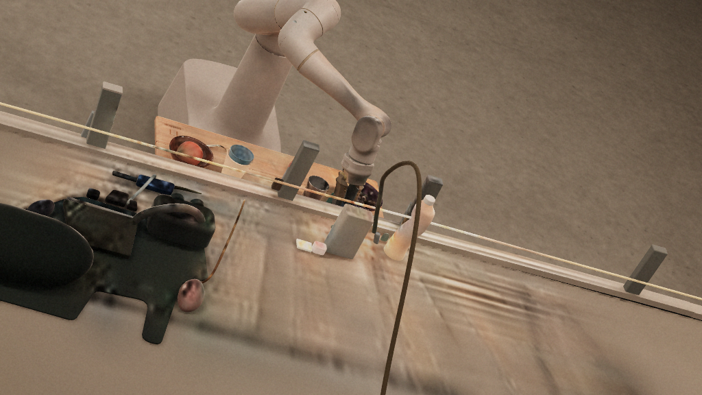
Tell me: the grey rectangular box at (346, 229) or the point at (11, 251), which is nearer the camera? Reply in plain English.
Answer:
The point at (11, 251) sits closer.
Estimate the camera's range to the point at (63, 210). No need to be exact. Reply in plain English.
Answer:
I'd estimate 417 centimeters.
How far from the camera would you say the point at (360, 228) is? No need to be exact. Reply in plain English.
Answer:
Approximately 448 centimeters.
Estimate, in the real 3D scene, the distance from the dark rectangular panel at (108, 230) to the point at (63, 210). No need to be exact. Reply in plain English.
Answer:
About 13 centimeters apart.
